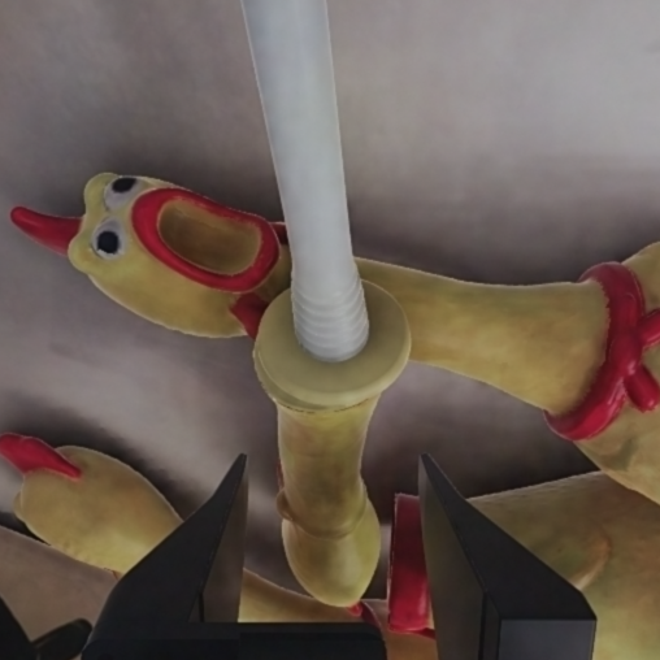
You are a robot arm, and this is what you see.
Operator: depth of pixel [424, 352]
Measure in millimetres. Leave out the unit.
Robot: 181
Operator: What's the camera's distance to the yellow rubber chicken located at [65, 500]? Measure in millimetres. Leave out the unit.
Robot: 230
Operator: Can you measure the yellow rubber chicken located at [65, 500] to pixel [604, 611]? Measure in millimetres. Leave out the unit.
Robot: 179
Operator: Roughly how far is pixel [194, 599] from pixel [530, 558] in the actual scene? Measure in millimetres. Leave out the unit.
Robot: 78
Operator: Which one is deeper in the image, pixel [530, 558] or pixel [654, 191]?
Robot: pixel [654, 191]
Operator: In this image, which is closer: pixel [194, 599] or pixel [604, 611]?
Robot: pixel [194, 599]
